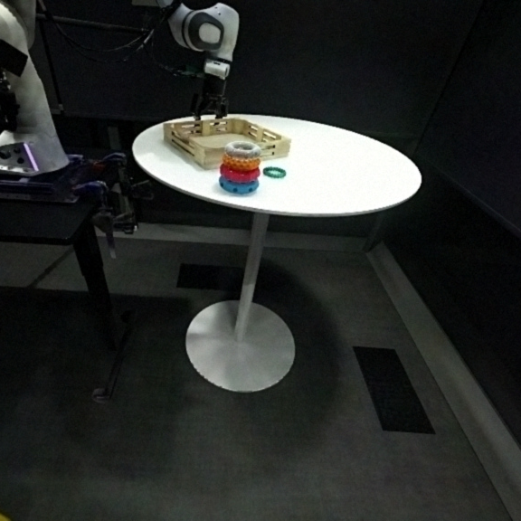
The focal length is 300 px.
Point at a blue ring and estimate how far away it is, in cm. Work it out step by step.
Position in the image: (226, 186)
Opposite edges: (219, 184), (258, 187)
Size in pixels = sqrt((258 - 219)^2 + (187 - 184)^2) = 39 px
Real size: about 9.2 cm
Distance = focal length * real size / size in pixels = 300 * 9.2 / 39 = 70.8 cm
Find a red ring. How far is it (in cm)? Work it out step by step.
Position in the image: (239, 175)
Opposite edges: (219, 172), (259, 175)
Size in pixels = sqrt((259 - 219)^2 + (175 - 172)^2) = 40 px
Real size: about 9.2 cm
Distance = focal length * real size / size in pixels = 300 * 9.2 / 40 = 69.0 cm
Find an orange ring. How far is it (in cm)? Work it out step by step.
Position in the image: (230, 165)
Opposite edges: (222, 161), (259, 165)
Size in pixels = sqrt((259 - 222)^2 + (165 - 161)^2) = 37 px
Real size: about 8.5 cm
Distance = focal length * real size / size in pixels = 300 * 8.5 / 37 = 68.9 cm
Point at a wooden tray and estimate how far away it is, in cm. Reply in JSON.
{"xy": [212, 148], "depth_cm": 80.5}
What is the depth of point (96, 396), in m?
1.33
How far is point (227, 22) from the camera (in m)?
0.90
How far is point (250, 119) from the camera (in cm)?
131.0
